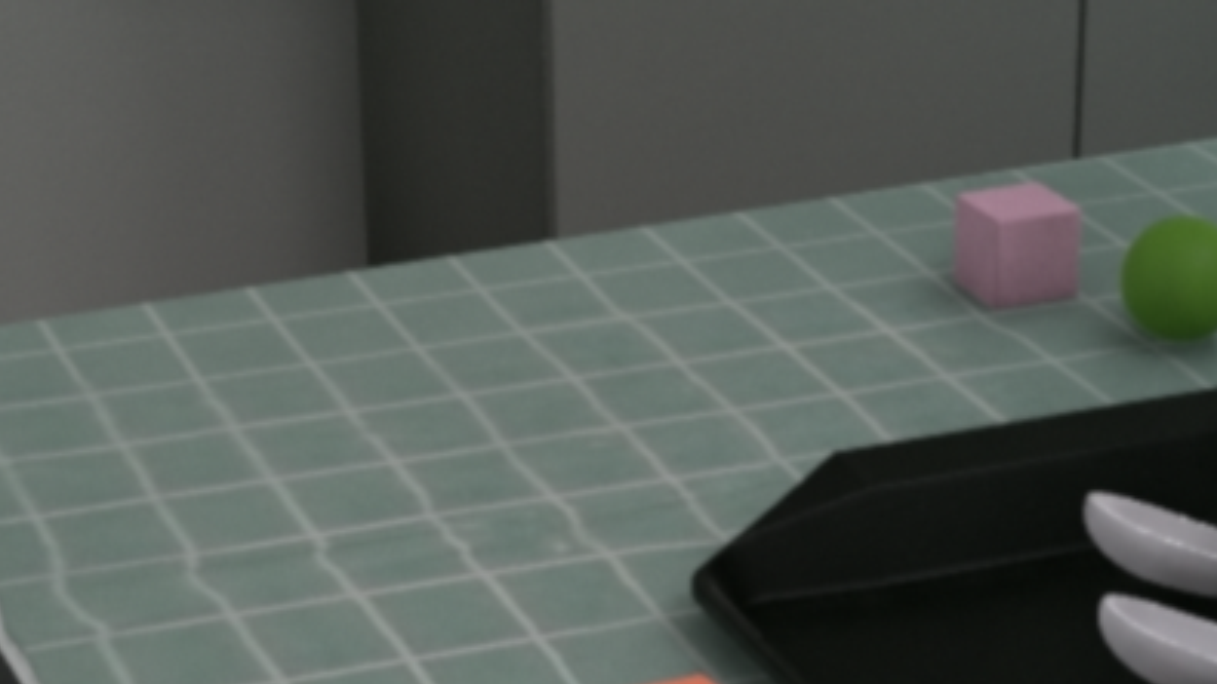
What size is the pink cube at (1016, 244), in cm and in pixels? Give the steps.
True span ≈ 4.3 cm
Opposite edges: (955, 244), (1078, 244)
Apparent span = 1078 - 955 = 123 px
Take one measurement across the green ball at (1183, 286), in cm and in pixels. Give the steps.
True span ≈ 4.2 cm
Opposite edges: (1183, 215), (1183, 342)
Apparent span = 342 - 215 = 127 px
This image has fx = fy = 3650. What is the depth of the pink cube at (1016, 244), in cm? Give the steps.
Depth = focal length * true span / apparent span = 3650 * 4.3 / 123 = 127.6 cm
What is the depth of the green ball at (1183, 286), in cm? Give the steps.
Depth = focal length * true span / apparent span = 3650 * 4.2 / 127 = 120.7 cm
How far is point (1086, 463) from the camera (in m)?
1.088
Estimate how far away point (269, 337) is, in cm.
127.5
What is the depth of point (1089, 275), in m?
1.303
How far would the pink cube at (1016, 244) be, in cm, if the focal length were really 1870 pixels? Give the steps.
Depth = focal length * true span / apparent span = 1870 * 4.3 / 123 = 65.4 cm
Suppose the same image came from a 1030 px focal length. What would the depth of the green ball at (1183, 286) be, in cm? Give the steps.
Depth = focal length * true span / apparent span = 1030 * 4.2 / 127 = 34.1 cm
